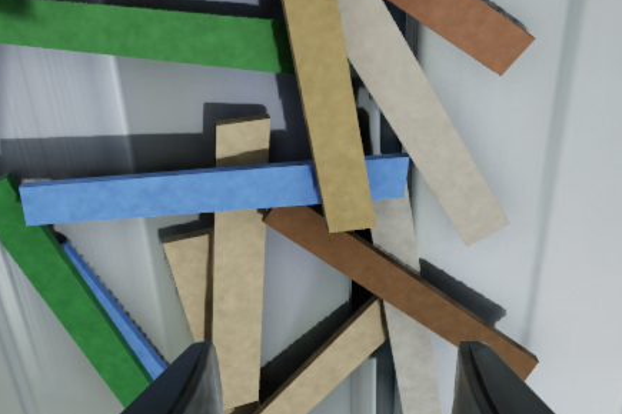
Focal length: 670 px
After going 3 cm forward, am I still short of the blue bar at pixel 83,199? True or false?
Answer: True
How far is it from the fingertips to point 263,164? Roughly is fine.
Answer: From the end effector fingertips to point 263,164 it is 7 cm.
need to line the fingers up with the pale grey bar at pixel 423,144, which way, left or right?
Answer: The pale grey bar at pixel 423,144 is positioned to the gripper's right.
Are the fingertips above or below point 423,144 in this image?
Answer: In the image, the fingertips are below point 423,144.
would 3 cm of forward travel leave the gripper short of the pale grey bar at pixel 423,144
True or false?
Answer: True
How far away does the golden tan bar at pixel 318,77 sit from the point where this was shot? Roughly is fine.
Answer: The distance from the camera to the golden tan bar at pixel 318,77 is 14 cm.
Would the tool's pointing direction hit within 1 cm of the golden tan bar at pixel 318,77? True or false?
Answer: False
